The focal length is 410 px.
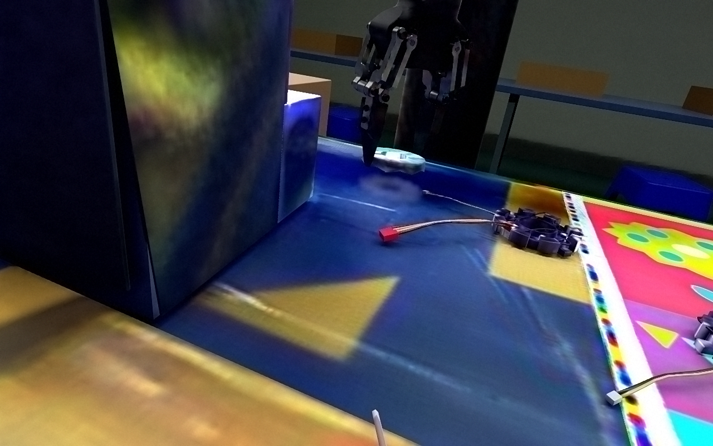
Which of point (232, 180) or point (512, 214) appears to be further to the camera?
point (512, 214)

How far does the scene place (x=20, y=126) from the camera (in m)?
0.140

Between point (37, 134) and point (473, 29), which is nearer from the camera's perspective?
point (37, 134)

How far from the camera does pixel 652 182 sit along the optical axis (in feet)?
5.437

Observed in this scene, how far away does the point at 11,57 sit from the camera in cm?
13.0

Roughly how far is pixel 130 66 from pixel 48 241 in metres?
0.078

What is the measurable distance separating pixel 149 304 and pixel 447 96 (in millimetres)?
305

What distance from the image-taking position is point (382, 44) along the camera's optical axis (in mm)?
325

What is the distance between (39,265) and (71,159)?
7.1 centimetres

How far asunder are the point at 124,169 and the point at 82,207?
19mm

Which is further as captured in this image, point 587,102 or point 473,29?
point 587,102

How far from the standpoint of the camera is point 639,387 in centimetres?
17.2

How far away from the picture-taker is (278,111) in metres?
0.233

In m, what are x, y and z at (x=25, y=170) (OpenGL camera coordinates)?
(-0.118, 0.019, -0.147)

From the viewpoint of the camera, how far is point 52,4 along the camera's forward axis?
11.9cm

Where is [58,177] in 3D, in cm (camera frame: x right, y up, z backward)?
(-10.3, 1.6, -14.3)

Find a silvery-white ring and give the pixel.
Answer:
[404,163]

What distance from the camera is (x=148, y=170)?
0.483 ft
